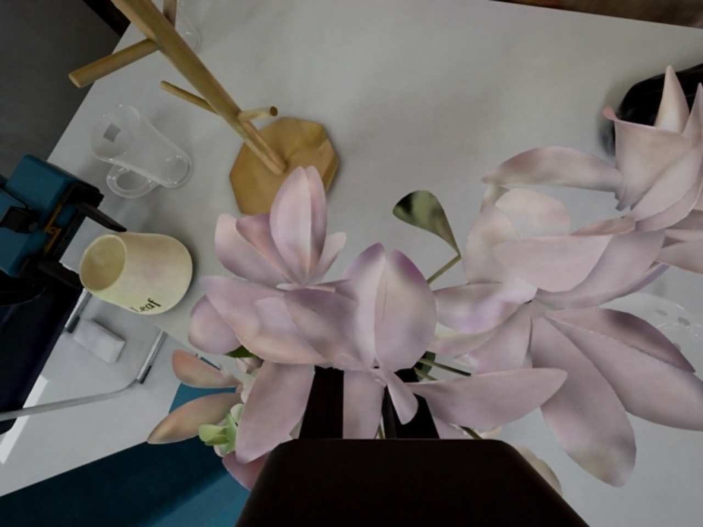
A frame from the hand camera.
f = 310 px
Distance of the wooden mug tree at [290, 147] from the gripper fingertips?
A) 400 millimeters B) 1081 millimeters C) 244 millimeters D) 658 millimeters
A
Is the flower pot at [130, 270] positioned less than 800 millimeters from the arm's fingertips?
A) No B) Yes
B
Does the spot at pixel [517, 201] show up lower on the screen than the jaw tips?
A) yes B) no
B
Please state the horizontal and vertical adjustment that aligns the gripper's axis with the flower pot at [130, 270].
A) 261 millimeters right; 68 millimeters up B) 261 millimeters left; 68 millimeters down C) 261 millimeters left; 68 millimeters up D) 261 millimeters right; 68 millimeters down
B
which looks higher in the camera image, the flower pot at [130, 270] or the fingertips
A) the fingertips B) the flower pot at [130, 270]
B
